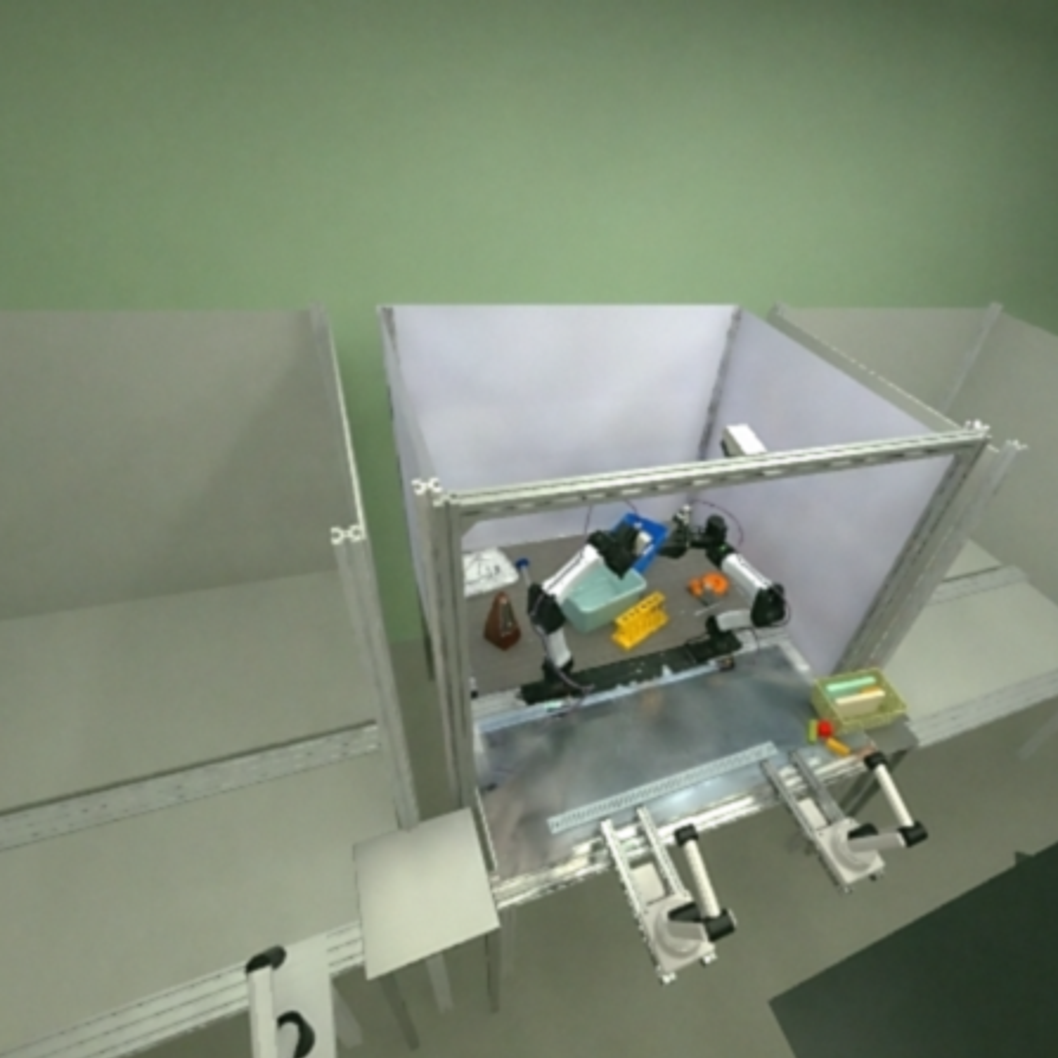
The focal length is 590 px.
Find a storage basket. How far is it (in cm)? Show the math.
Pixel: (886, 718)
Edge pixels: (816, 709), (897, 692)
Size in the image = √((897 - 816)² + (709 - 692)²) = 83 px
Actual size ≈ 27.9 cm
Depth = focal length · actual size / size in the image = 590 · 27.9 / 83 = 198.3 cm
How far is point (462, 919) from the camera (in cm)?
137.6
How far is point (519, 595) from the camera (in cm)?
220.8
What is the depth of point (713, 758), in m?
1.784
